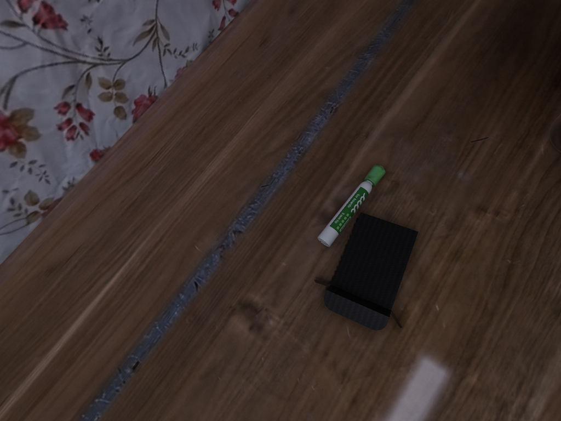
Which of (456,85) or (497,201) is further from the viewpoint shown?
(456,85)

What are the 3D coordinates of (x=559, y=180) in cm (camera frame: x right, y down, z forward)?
(32.0, -3.4, 38.6)

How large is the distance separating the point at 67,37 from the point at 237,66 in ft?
0.786

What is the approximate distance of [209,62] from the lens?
0.576 m

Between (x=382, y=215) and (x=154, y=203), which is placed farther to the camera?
(x=154, y=203)

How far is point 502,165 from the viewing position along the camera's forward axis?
405 millimetres

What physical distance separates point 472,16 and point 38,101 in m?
0.627

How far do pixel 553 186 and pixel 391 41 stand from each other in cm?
30.1

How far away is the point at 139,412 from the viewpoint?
1.231ft

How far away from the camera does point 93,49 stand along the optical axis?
46.2 cm

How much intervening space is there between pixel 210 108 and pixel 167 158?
0.343ft

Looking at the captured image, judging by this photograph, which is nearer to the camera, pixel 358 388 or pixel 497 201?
pixel 358 388

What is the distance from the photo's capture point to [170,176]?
0.496 meters

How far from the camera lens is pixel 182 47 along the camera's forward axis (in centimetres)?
55.8

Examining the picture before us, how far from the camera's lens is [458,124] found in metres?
0.438

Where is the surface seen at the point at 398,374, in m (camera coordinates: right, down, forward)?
(0.119, 0.167, 0.341)

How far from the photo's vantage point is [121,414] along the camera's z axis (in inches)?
14.88
